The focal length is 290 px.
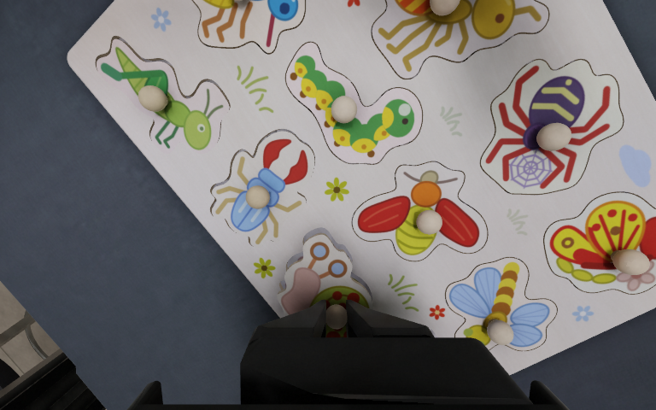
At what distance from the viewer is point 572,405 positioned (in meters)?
0.180

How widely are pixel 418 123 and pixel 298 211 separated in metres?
0.078

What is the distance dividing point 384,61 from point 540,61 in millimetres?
71

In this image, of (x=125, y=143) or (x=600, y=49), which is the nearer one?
(x=600, y=49)

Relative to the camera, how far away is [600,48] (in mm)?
128

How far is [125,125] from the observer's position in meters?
0.159

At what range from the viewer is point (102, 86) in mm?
155

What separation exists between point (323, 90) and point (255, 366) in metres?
0.123

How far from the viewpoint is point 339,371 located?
2.96 inches

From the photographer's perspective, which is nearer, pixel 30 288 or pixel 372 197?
pixel 372 197

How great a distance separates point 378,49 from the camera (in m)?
0.138

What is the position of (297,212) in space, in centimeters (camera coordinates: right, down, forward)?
(-1.7, 0.4, 16.1)

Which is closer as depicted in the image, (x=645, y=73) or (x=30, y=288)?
(x=645, y=73)

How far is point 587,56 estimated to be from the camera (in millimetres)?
129

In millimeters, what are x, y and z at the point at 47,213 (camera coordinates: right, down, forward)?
(-182, 6, 186)

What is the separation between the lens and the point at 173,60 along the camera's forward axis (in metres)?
0.148

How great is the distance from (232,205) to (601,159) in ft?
0.624
